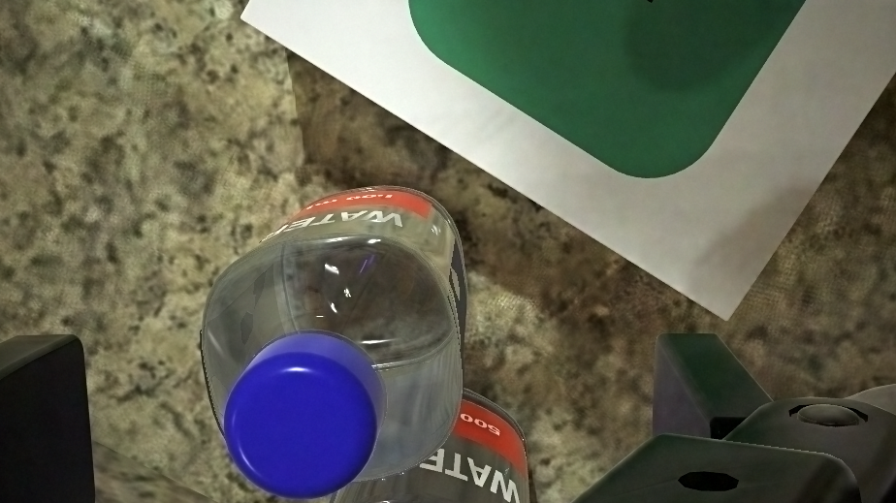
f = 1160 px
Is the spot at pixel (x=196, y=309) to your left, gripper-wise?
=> yes
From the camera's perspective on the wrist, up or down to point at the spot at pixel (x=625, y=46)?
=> up
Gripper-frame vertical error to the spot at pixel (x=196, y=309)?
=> 3.9 cm down
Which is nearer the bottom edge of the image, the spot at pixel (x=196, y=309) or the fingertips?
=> the fingertips
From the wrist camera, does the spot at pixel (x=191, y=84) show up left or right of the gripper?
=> left
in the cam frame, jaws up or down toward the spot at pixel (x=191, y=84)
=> up
